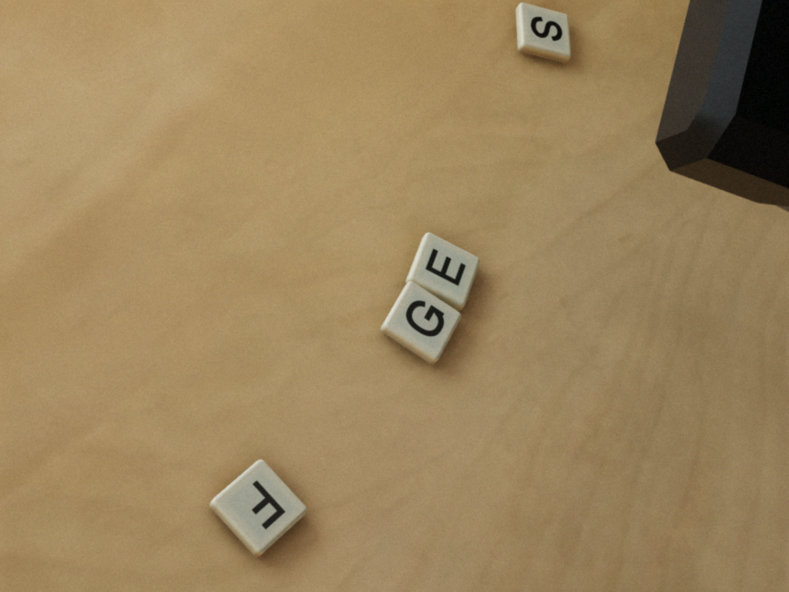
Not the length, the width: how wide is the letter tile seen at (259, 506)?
1.9 cm
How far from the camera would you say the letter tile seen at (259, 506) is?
36.9 cm
